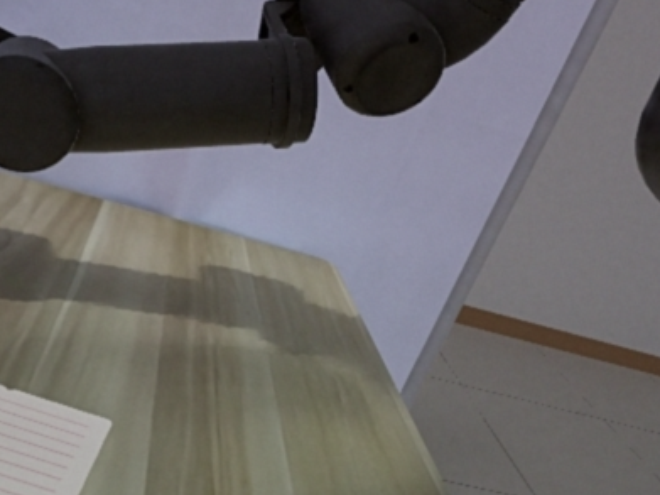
estimated depth of the spot at pixel (345,223): 32.8 inches
the spot at pixel (394,183) distance from lens: 32.5 inches
camera range to the spot at pixel (411,240): 33.8 inches
camera-to-spot at pixel (444,17) distance: 18.9 inches
larger camera distance the spot at pixel (223,58) or the spot at pixel (21,450): the spot at pixel (223,58)
